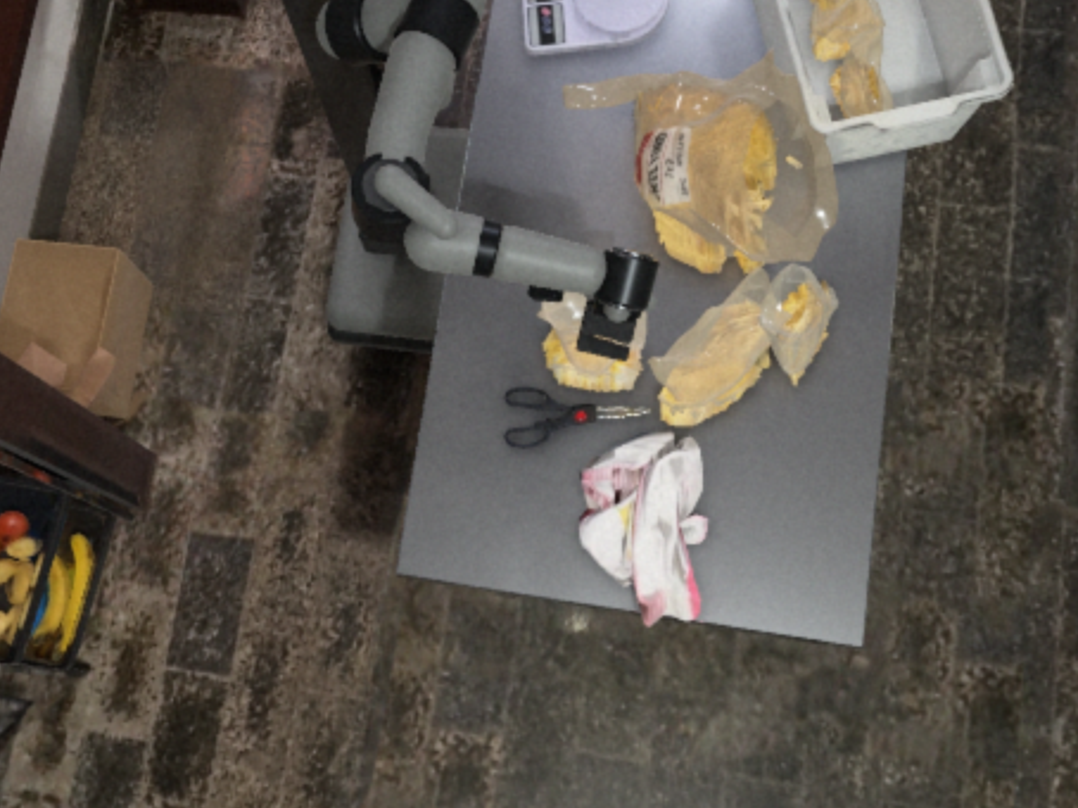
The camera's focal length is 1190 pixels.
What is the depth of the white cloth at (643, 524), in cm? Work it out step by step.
Real size ≈ 26.6 cm
Endpoints: (643, 432), (643, 622)
Apparent size = 622 − 432 = 190 px
Distance from the camera = focal length × real size / apparent size = 1190 × 26.6 / 190 = 166.6 cm
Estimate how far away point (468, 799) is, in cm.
246.1
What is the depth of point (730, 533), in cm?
167.2
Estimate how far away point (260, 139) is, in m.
2.848
